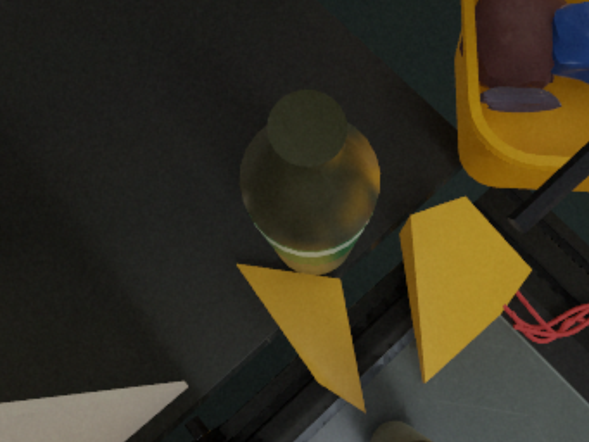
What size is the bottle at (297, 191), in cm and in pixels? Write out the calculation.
Physical size ≈ 5.6 cm
Edge pixels: (255, 225), (365, 138)
Size in pixels = √((365 - 255)² + (225 - 138)²) = 140 px
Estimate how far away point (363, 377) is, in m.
0.272
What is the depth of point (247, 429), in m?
0.272
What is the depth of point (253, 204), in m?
0.154
